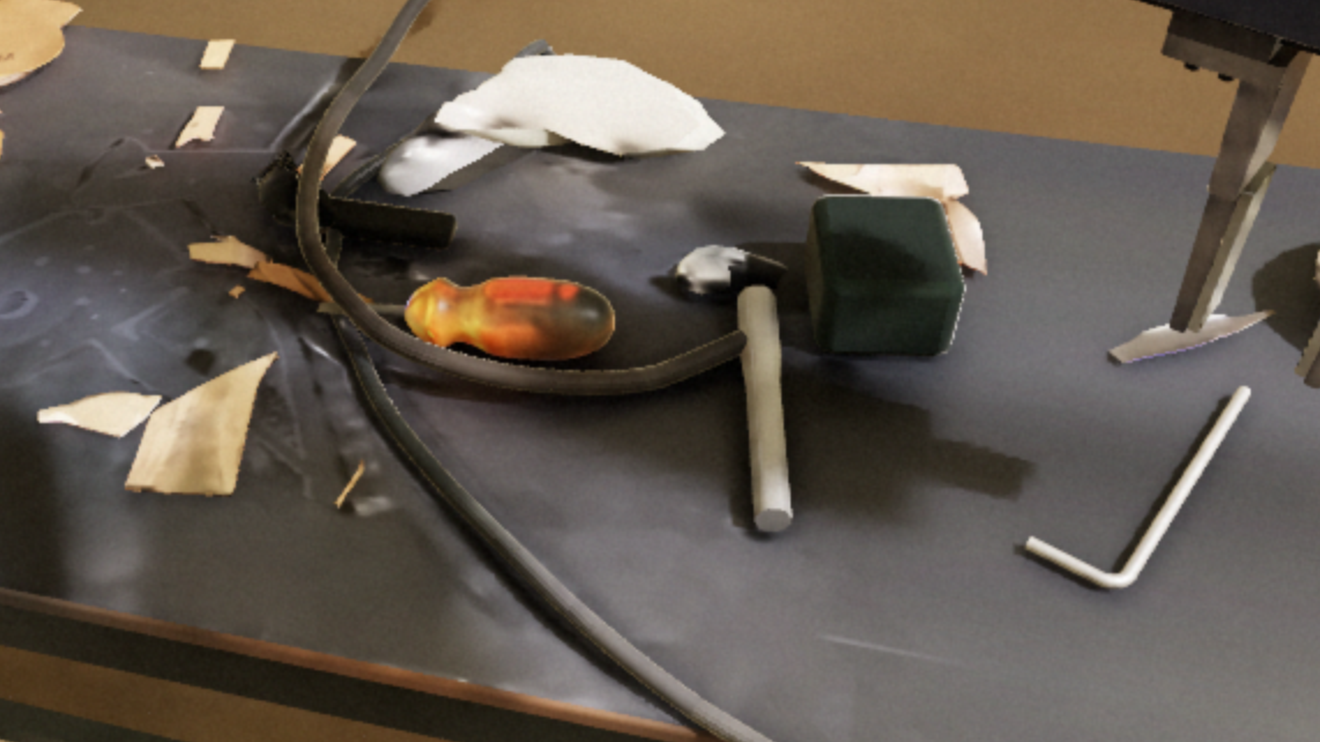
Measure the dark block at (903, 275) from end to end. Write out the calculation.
True span ≈ 5.7 cm
Opposite edges: (805, 275), (961, 275)
Span in pixels = 961 - 805 = 156 px
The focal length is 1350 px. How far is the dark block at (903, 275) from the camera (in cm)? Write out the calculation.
Distance = focal length · true span / span in pixels = 1350 · 5.7 / 156 = 49.3 cm
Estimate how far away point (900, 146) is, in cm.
57.4
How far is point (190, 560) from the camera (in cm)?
41.9
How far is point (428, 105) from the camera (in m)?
0.610
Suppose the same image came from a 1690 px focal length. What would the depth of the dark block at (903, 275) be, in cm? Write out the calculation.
Distance = focal length · true span / span in pixels = 1690 · 5.7 / 156 = 61.8 cm
